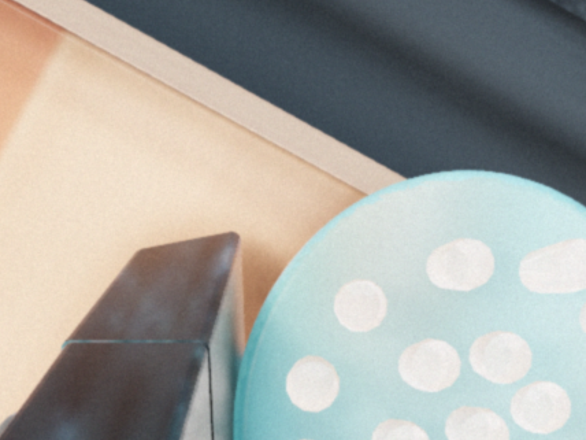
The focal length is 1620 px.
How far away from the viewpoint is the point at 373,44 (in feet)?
1.457

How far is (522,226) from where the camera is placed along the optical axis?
13.9 centimetres

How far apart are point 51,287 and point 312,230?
2.5 cm

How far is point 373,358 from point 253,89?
8.45 inches

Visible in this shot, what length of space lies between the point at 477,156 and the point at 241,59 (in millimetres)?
69

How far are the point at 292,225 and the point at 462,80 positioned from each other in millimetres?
319

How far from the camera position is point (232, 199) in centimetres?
15.0

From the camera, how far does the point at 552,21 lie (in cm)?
64.6

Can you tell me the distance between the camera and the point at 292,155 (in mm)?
149

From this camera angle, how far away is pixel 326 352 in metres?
0.138

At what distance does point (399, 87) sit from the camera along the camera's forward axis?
418 mm

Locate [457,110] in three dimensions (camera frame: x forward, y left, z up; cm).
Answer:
(42.9, -4.4, 2.9)

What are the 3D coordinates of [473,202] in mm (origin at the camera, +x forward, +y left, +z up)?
(139, -15, 2)

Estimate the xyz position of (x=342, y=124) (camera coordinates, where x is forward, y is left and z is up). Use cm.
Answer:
(36.1, -1.1, 2.1)

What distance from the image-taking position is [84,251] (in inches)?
6.04

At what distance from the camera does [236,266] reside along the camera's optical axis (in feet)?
0.462
